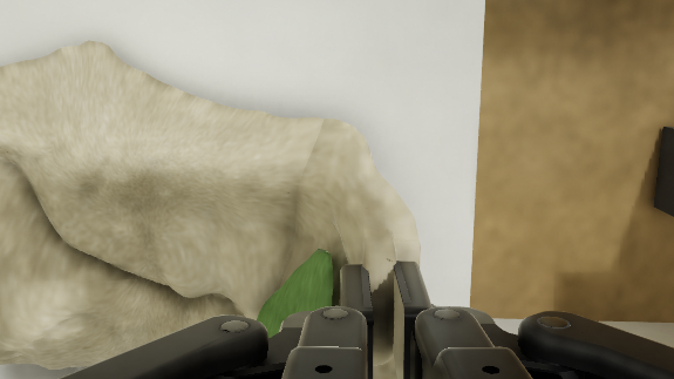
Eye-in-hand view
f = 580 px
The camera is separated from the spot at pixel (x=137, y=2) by 0.206 meters.
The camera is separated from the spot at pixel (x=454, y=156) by 0.216 meters.
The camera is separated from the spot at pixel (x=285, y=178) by 0.194 meters.
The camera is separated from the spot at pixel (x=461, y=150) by 0.215 meters.
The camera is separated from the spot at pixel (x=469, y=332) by 0.102 meters.
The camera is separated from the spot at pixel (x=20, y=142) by 0.200 meters.
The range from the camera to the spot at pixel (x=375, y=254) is 0.148 meters.
